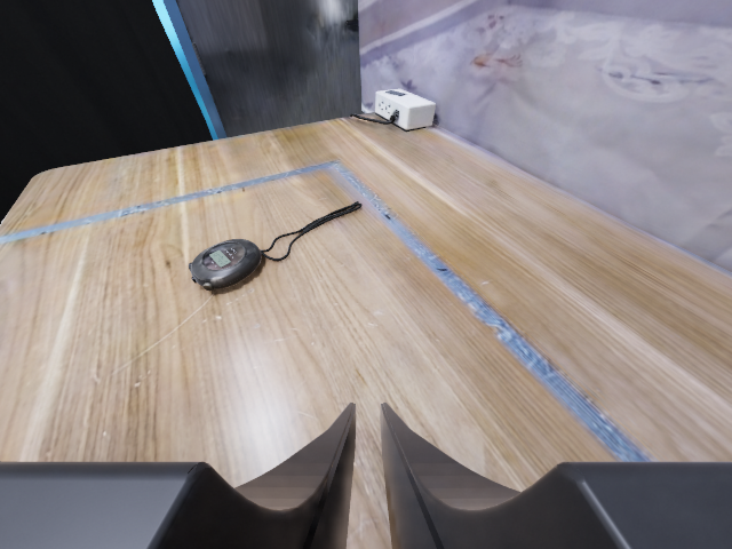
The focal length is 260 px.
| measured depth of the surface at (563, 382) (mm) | 205 |
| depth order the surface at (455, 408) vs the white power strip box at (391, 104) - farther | white power strip box at (391, 104) |
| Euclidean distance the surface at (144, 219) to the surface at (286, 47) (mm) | 1589 |
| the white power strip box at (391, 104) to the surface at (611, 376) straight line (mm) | 599 |
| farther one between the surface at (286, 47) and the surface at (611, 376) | surface at (286, 47) |
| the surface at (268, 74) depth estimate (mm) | 1467 |
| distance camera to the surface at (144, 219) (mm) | 356 |
